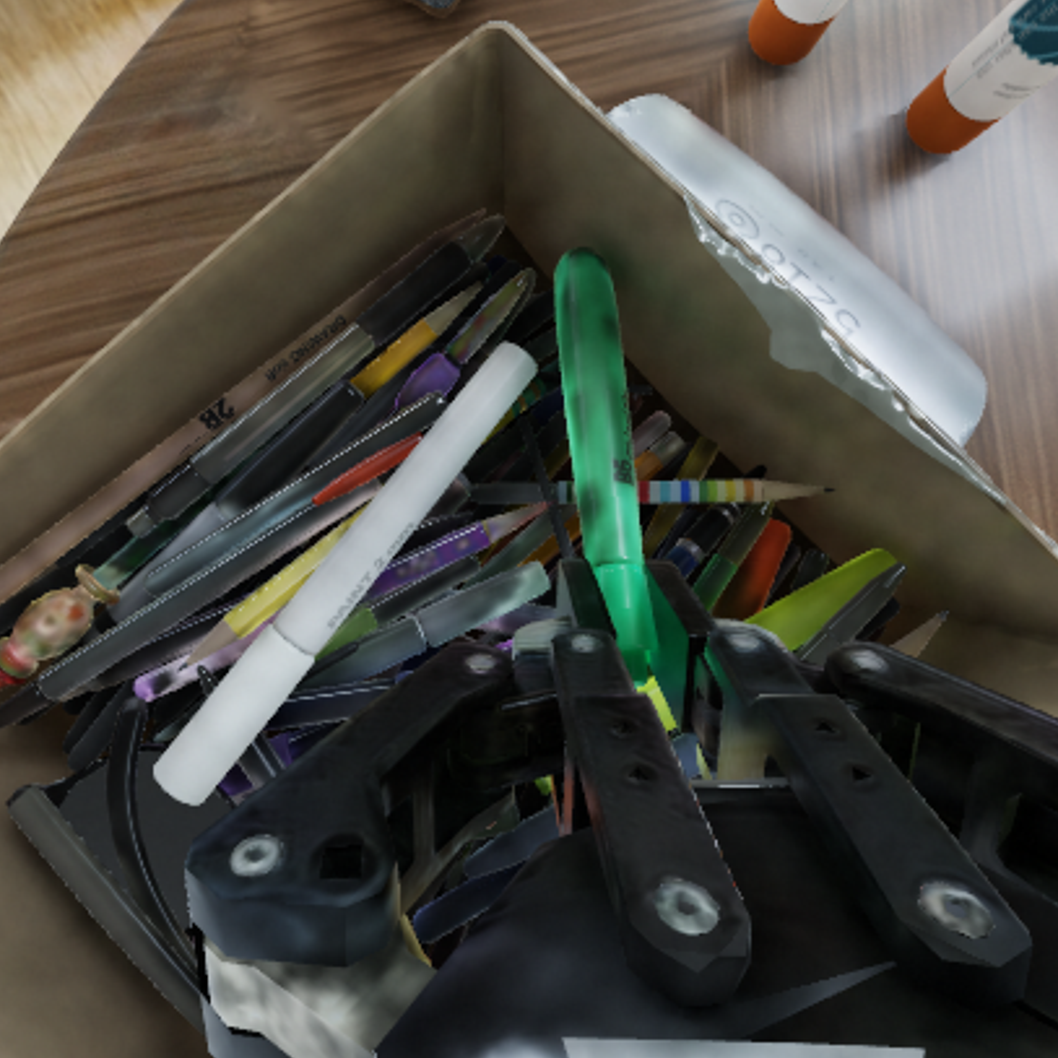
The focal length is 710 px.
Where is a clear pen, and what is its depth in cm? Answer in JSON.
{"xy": [269, 409], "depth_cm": 20.2}
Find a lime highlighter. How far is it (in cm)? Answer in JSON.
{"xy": [788, 614], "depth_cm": 20.1}
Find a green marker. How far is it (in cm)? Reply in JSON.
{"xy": [614, 562], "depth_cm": 16.0}
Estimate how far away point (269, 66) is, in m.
0.28
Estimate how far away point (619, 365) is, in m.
0.19
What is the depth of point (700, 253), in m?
0.17
